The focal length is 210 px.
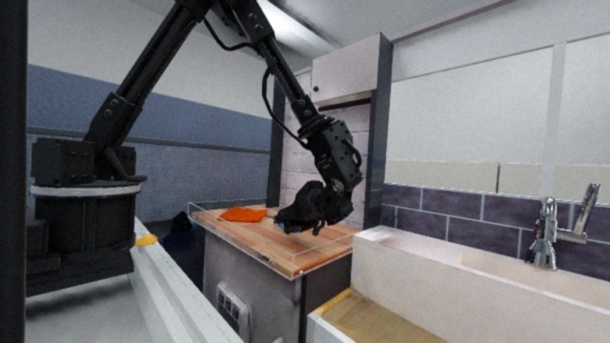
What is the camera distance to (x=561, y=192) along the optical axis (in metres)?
0.650

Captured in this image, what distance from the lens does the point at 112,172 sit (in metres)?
0.278

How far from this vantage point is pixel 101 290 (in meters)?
0.286

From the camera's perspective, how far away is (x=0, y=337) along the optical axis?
0.121m

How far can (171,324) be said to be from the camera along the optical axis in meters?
0.183

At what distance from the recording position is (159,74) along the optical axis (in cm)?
26.6

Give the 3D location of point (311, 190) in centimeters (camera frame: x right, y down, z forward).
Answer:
(0.9, 2.8, 32.3)

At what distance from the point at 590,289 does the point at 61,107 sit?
0.918 m

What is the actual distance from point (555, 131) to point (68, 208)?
0.605 m

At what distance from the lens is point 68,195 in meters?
0.220

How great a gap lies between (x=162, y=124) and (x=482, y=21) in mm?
721

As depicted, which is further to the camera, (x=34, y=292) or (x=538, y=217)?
(x=538, y=217)

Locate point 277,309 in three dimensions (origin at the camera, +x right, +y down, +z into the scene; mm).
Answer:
(-43, 216, 338)

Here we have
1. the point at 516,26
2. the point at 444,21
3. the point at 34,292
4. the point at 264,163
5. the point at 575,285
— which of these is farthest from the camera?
the point at 264,163

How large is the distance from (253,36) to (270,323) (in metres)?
0.417

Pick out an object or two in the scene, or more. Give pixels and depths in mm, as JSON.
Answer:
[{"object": "orange cloth", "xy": [252, 215], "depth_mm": 538}]

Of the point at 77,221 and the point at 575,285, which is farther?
the point at 575,285

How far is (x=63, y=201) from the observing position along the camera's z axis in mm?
223
